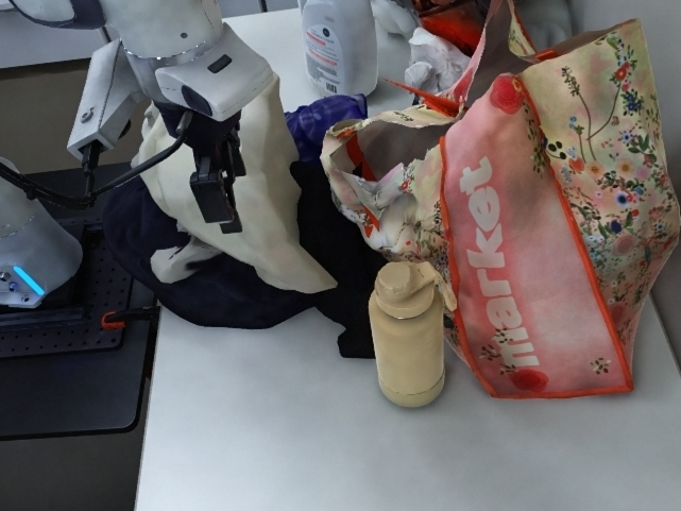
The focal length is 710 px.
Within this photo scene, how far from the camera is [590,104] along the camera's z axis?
2.631 feet

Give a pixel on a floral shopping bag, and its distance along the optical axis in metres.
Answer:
[522,187], 0.849 metres

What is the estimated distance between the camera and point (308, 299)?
1.088 m

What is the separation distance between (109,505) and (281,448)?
1166 millimetres

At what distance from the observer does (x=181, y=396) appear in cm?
103.7

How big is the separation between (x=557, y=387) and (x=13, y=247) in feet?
2.822

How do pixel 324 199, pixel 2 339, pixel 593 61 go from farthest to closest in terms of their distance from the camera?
1. pixel 2 339
2. pixel 324 199
3. pixel 593 61

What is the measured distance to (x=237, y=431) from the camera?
0.991m

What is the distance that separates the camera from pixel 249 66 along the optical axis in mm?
586

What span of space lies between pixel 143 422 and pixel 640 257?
5.201 feet

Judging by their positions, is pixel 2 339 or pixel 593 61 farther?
pixel 2 339

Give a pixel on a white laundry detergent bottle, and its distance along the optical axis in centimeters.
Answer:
(341, 7), 124.4 centimeters

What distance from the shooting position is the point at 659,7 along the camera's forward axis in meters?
0.957

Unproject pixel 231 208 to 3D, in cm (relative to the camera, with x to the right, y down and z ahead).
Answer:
(-10.7, -4.5, 68.8)

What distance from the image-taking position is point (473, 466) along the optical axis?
0.921m

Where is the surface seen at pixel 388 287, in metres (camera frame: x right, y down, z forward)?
(0.053, 0.037, 0.798)

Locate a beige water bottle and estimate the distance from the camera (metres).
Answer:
(397,359), 0.881 metres

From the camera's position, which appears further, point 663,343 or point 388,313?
point 663,343

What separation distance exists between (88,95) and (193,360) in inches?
20.86

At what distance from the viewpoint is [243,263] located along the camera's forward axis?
1.087m
